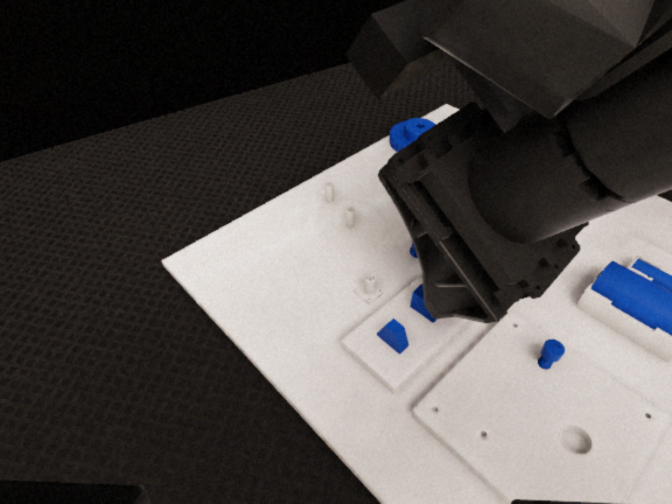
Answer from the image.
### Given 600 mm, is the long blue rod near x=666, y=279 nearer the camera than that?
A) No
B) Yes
B)

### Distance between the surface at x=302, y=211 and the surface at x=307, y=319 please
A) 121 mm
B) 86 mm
A)

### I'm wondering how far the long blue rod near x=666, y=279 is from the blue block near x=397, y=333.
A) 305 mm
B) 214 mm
B)

